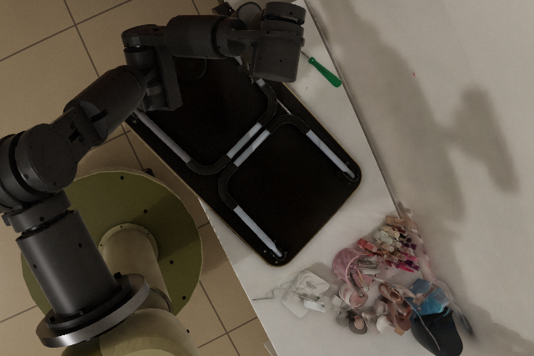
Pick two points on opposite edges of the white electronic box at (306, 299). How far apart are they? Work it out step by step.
Actual span ≈ 11.1 cm
Edges: (296, 315), (321, 278)
Span in the image = √((321 - 296)² + (315 - 278)²) = 45 px
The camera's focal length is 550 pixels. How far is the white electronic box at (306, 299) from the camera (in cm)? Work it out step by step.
Depth = focal length · actual span / span in the image = 550 · 11.1 / 45 = 135.7 cm
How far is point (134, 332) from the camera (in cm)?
62.0
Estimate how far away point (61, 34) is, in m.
2.006
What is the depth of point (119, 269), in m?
1.227
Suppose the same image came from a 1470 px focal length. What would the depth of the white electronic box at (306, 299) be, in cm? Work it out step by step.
Depth = focal length · actual span / span in the image = 1470 · 11.1 / 45 = 362.6 cm
